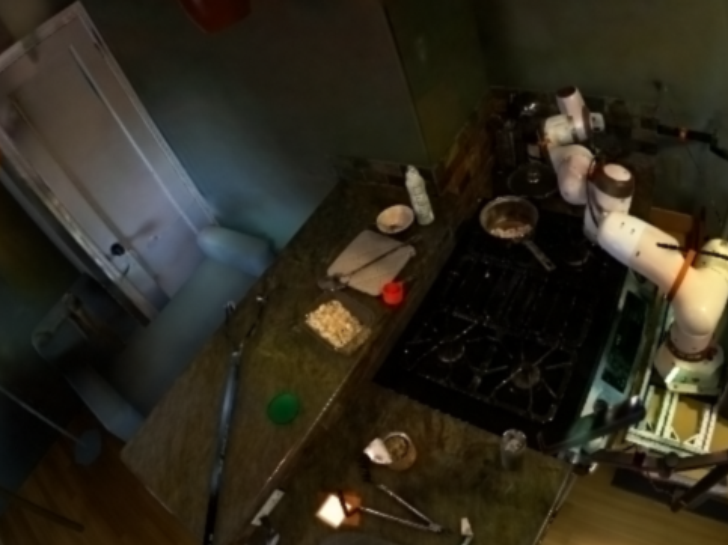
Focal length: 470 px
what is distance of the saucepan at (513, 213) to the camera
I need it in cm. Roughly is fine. 144
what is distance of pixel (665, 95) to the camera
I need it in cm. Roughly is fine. 123
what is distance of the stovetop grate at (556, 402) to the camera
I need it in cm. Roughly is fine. 106
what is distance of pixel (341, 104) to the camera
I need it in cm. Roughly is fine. 138
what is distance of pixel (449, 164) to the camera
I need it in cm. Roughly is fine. 145
